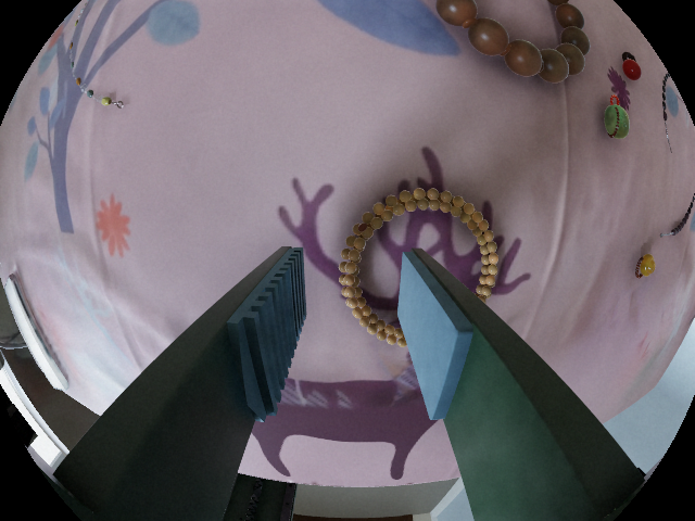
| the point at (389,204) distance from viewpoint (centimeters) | 8.6 |
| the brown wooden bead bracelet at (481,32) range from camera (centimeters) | 5.7 |
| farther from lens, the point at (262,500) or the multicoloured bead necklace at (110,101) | point at (262,500) |
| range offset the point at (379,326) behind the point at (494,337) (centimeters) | 6.9 |
